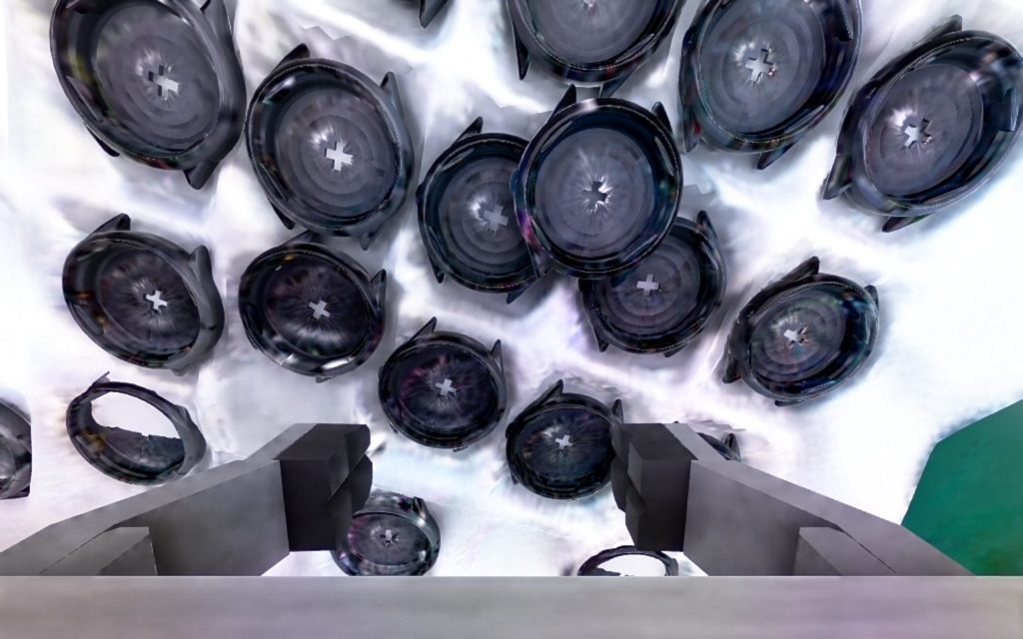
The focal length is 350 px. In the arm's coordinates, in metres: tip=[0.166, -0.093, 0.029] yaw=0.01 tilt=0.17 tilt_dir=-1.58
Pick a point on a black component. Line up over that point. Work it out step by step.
Black component: at (598, 245)
Spot straight below the gripper: (499, 363)
Error right in the picture ≈ 0.030 m
Error up in the picture ≈ 0.042 m
Picture right, in the arm's axes = (cos(yaw), sin(yaw)) = (cos(0.01), sin(0.01)) = (1.000, 0.010)
Picture up, in the arm's axes = (-sin(yaw), cos(yaw)) = (-0.010, 1.000)
Move = error right · picture right + error up · picture up = 0.030 · (1.000, 0.010) + 0.042 · (-0.010, 1.000) = (0.030, 0.042) m
New position = tip + move = (0.166, -0.093) + (0.030, 0.042) = (0.196, -0.051) m
Length of the move = √(0.030² + 0.042²) = 0.052 m
Lined up already (within 0.02 m)? 0.052 ≥ 0.02, so no
